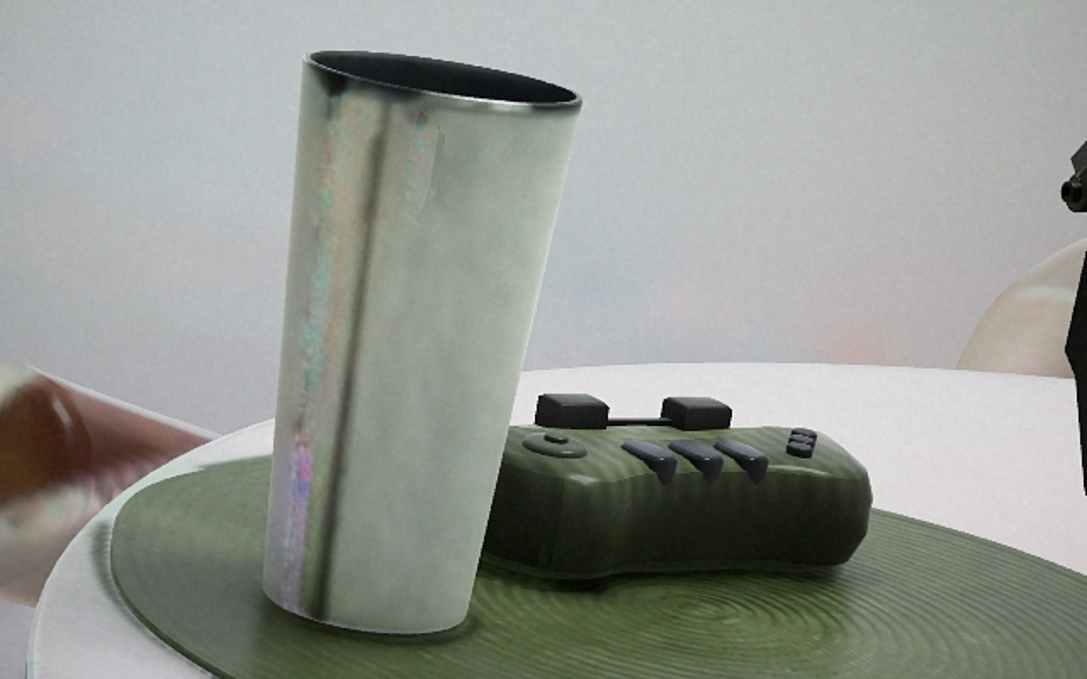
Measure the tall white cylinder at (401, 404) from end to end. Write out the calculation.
True span ≈ 17.6 cm
Edges: (373, 631), (445, 59)
Apparent span = √((445 − 373)² + (631 − 59)²) = 577 px
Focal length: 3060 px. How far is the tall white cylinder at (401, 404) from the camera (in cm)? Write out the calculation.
Distance = focal length × true span / apparent span = 3060 × 17.6 / 577 = 93.3 cm
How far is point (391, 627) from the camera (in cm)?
89.7
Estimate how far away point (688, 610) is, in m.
0.97
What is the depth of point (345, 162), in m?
0.87
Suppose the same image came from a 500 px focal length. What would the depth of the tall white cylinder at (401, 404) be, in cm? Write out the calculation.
Distance = focal length × true span / apparent span = 500 × 17.6 / 577 = 15.3 cm
